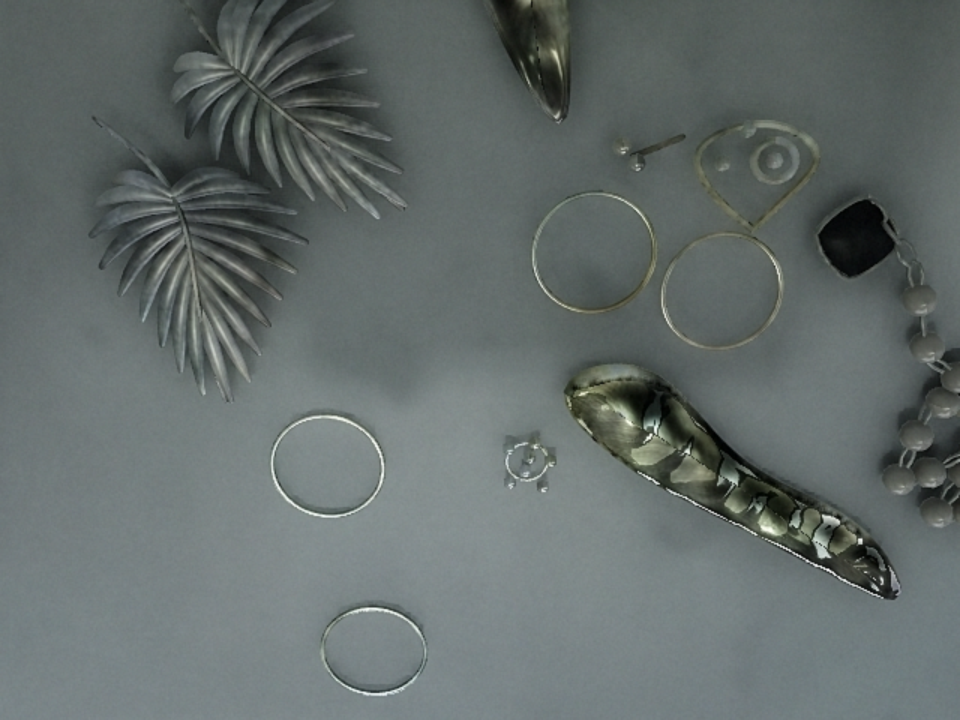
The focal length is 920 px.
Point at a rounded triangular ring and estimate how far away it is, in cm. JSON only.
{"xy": [752, 125], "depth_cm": 13.5}
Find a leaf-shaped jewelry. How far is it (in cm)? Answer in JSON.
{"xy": [180, 290], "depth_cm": 14.2}
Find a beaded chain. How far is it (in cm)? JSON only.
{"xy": [864, 233], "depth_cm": 14.1}
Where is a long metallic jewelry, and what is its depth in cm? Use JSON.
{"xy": [686, 458], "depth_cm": 15.5}
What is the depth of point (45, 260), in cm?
14.5
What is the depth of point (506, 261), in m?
0.145
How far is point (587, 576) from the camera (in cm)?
16.6
